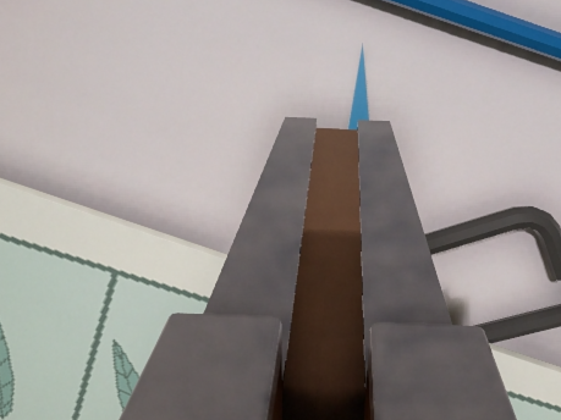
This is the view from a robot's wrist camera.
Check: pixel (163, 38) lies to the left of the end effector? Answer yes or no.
yes

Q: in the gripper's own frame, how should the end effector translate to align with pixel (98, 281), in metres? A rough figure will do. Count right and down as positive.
(-0.04, 0.02)

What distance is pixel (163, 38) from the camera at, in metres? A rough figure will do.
0.09

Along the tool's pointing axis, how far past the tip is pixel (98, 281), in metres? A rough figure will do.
0.01

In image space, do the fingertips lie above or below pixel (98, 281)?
above

